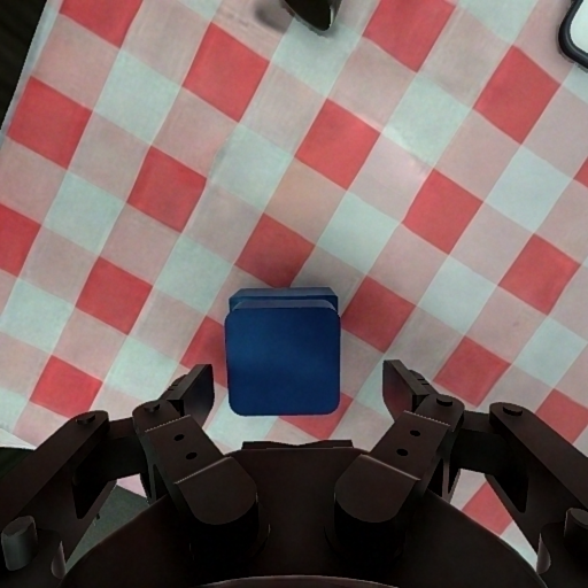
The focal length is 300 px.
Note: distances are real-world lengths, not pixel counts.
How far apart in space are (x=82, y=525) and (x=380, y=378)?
0.18m

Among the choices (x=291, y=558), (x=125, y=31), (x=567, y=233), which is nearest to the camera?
(x=291, y=558)

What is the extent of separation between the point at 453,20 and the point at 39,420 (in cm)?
38.5

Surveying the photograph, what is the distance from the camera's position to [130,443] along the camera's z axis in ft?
0.31

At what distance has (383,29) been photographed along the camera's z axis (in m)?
0.18

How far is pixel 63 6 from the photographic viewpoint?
180 mm

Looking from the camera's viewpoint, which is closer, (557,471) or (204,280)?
(557,471)

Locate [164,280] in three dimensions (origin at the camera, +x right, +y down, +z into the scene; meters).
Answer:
(-0.089, -0.009, 0.207)

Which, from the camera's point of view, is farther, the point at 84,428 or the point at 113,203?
the point at 113,203

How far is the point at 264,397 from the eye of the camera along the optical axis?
160 mm

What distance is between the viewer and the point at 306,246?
0.20 meters

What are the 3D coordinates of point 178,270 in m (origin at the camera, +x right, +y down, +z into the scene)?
(-0.079, -0.016, 0.207)

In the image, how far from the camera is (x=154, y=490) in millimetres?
81

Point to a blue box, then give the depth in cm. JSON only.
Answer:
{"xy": [298, 360], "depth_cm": 15.7}

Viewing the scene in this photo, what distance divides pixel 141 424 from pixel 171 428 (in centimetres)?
1.8

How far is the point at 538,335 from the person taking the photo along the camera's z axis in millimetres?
212

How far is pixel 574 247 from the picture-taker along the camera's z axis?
204 mm

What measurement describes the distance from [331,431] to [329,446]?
0.15 meters
